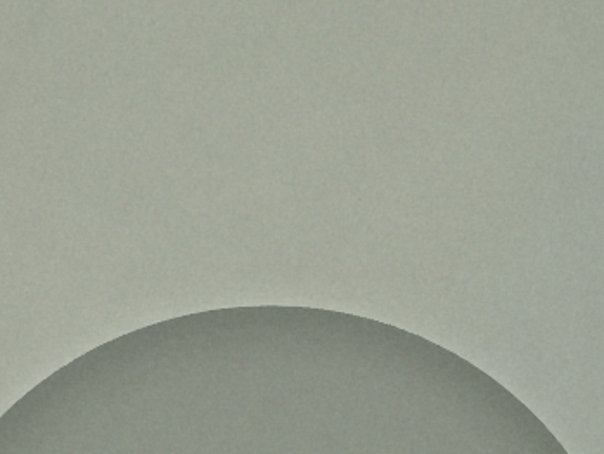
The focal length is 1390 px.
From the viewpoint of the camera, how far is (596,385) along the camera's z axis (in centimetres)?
13.6

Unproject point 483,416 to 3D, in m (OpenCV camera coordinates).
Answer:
(0.025, 0.026, 0.192)

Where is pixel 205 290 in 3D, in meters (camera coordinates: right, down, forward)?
(-0.011, 0.007, 0.161)

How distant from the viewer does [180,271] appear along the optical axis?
0.15 meters

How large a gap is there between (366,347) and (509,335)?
5.6 centimetres

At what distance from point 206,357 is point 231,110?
77 millimetres

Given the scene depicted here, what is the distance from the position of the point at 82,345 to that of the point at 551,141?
0.07 metres

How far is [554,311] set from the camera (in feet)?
0.45

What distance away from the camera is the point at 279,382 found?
7.80 inches

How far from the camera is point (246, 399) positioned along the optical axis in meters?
0.20

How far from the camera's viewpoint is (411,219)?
0.465 ft

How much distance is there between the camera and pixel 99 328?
16.0 cm

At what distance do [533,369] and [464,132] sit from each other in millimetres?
32

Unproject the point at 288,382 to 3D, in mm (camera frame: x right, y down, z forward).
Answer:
(-2, 22, 198)

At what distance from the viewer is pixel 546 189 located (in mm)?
126

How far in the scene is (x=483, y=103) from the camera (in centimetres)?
12.3

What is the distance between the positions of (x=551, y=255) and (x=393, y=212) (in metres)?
0.02
